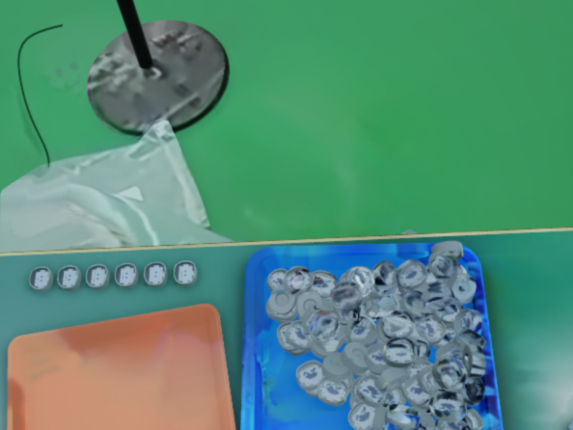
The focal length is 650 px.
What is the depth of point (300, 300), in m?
0.673
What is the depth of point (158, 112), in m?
1.748
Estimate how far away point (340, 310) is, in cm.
64.3
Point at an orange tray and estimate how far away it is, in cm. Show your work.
Position in the image: (91, 409)
Edges: (7, 408), (227, 374)
Span in pixels = sqrt((227 - 7)^2 + (408 - 374)^2) = 223 px
True span ≈ 24.0 cm
Depth = focal length * true span / span in pixels = 650 * 24.0 / 223 = 70.0 cm
